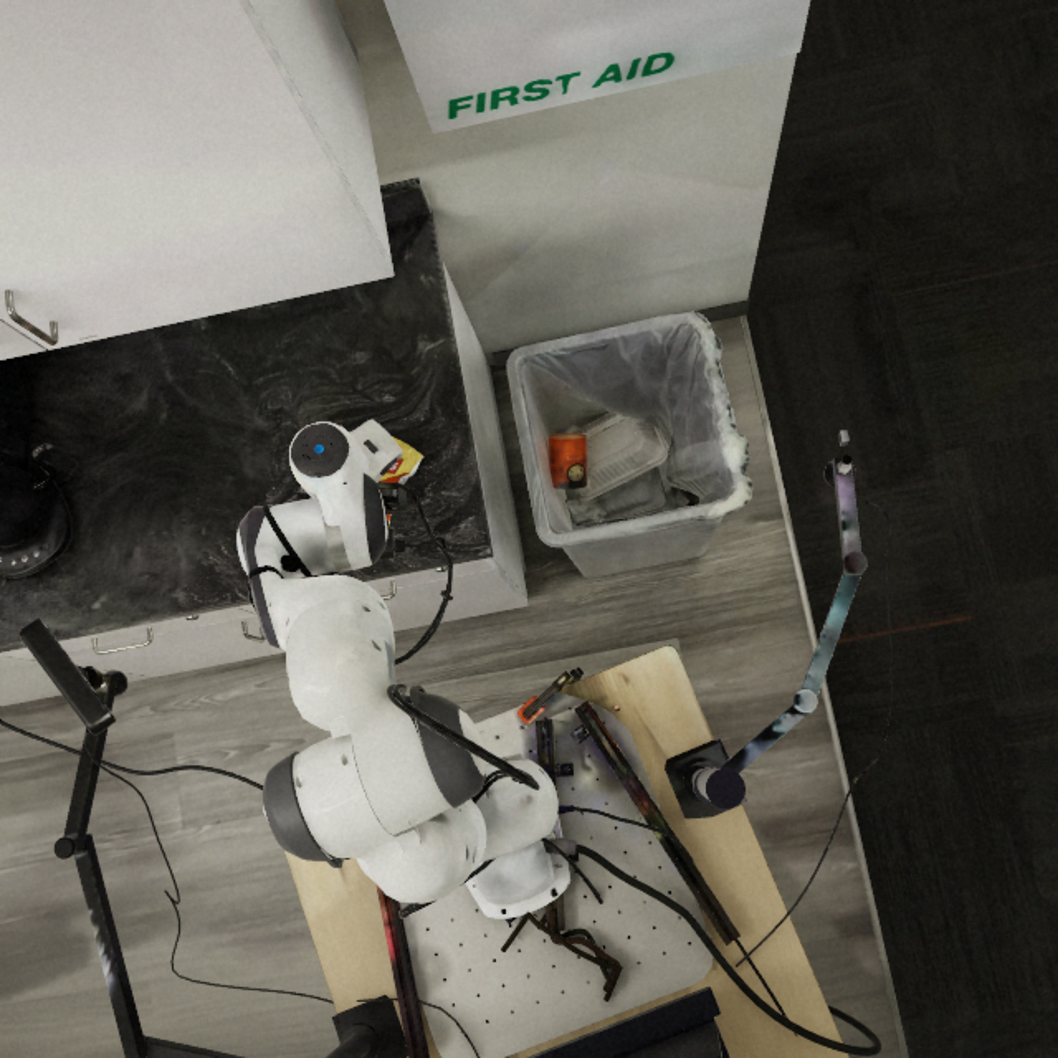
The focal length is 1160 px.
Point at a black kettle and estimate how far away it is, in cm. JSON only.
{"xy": [19, 483], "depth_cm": 189.0}
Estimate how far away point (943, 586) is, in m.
2.633
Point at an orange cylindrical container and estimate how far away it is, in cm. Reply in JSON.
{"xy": [574, 445], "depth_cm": 231.9}
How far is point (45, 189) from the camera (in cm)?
116.0
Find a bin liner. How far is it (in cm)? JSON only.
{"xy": [579, 382], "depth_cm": 217.6}
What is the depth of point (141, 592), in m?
1.931
